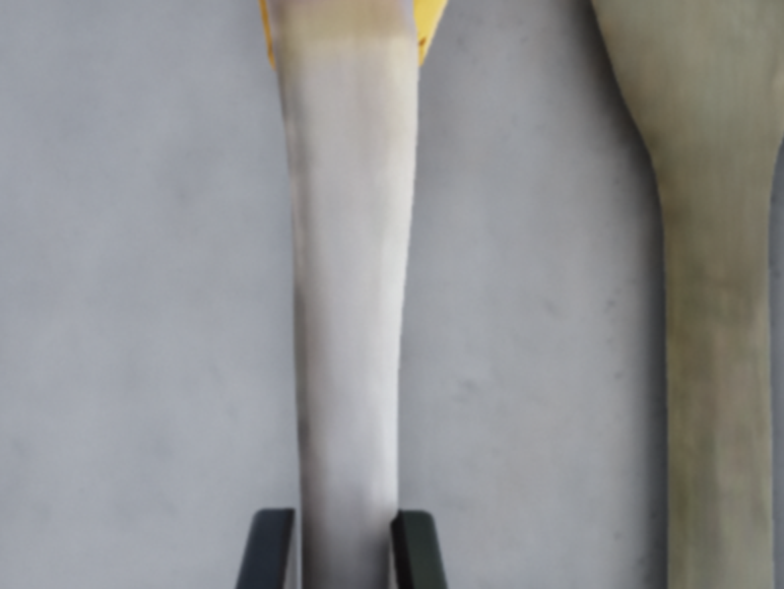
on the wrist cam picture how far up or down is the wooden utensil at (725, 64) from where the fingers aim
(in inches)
up: 3.2

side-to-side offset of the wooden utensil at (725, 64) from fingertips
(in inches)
right: 3.1

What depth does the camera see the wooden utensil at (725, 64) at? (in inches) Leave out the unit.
5.7

